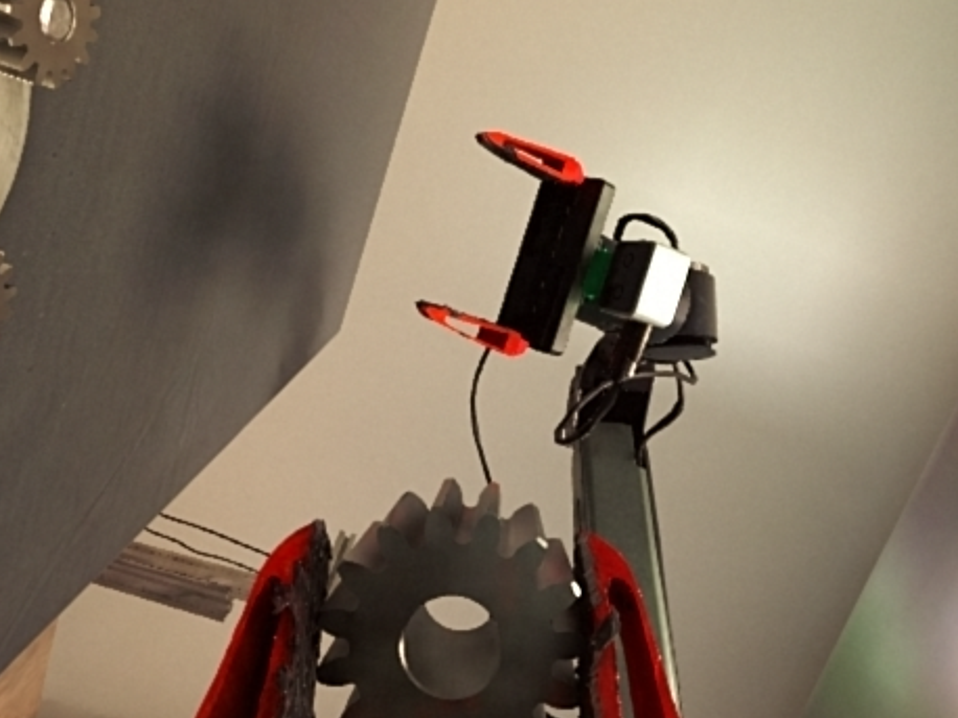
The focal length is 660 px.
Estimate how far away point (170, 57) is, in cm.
33.5
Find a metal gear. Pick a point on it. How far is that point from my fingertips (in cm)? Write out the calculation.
Where the fingertips would meet: at (456, 555), depth ≈ 11.8 cm
Metal gear: at (429, 691), depth ≈ 10.1 cm
Ahead = object depth - fingertip depth = 10.1 - 11.8 = -1.7 cm
Right of the fingertips ≈ -0.3 cm
Down from the fingertips ≈ 1.5 cm
Straight-line distance = √(ahead² + right² + down²) = √((-1.7)² + (-0.3)² + 1.5²) = 2.3 cm
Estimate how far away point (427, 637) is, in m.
0.117
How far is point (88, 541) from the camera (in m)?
0.425
